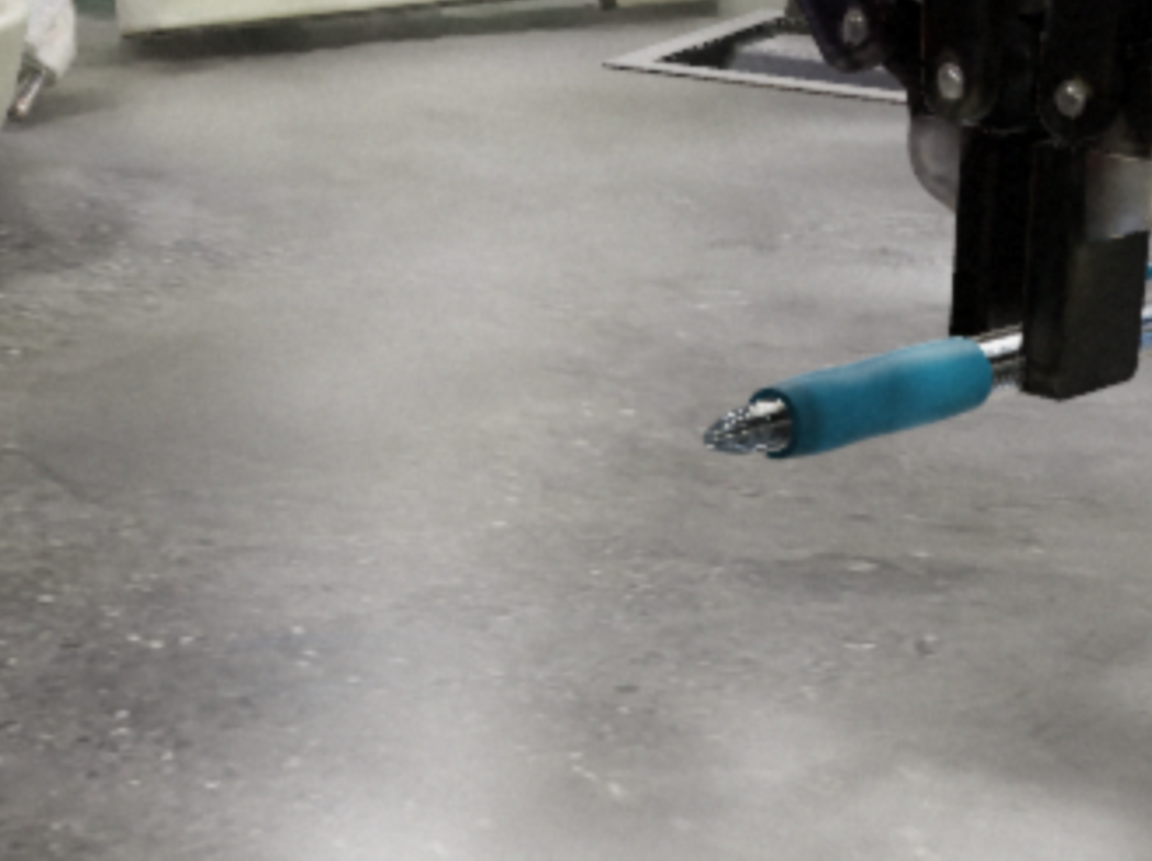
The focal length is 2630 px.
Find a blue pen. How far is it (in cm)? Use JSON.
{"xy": [765, 425], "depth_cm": 34.0}
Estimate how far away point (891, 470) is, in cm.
55.4
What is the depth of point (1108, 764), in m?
0.424
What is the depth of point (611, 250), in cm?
71.7
